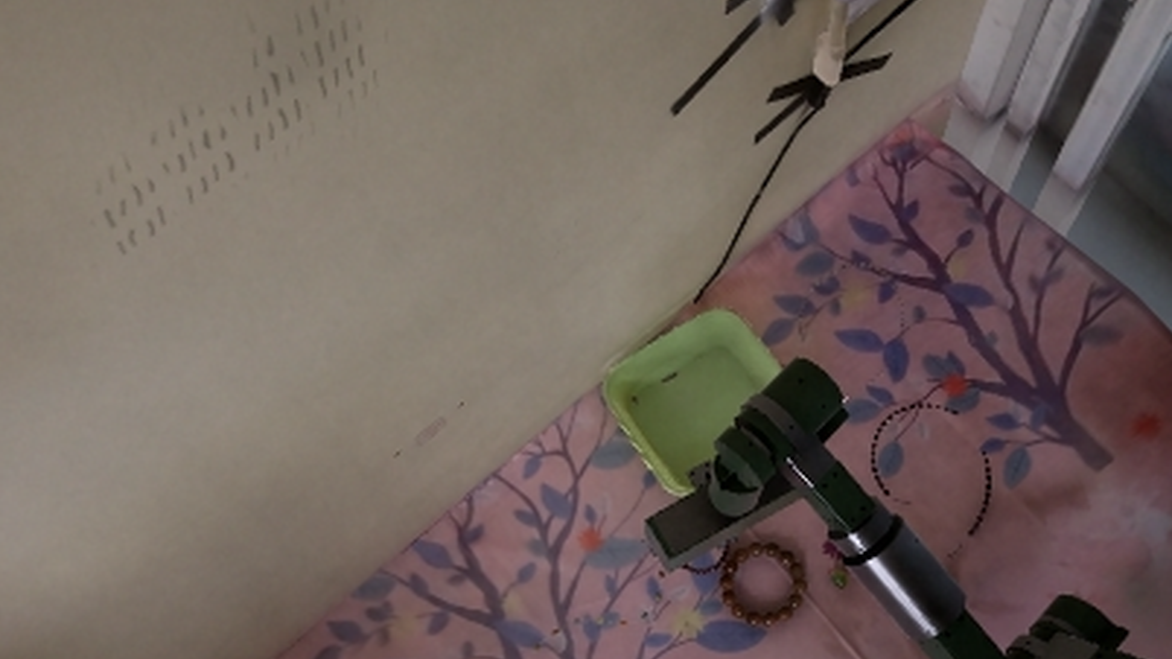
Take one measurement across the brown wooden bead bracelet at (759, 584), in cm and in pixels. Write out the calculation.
Real size ≈ 9.0 cm
Opposite edges: (720, 584), (806, 584)
Size in pixels = 806 - 720 = 86 px
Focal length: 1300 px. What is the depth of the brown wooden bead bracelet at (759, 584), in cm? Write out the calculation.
Depth = focal length * real size / size in pixels = 1300 * 9.0 / 86 = 136.0 cm
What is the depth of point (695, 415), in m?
1.433
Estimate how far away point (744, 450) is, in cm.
99.1
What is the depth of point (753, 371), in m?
1.426
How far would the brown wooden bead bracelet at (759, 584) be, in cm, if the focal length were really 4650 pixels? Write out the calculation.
Depth = focal length * real size / size in pixels = 4650 * 9.0 / 86 = 486.6 cm
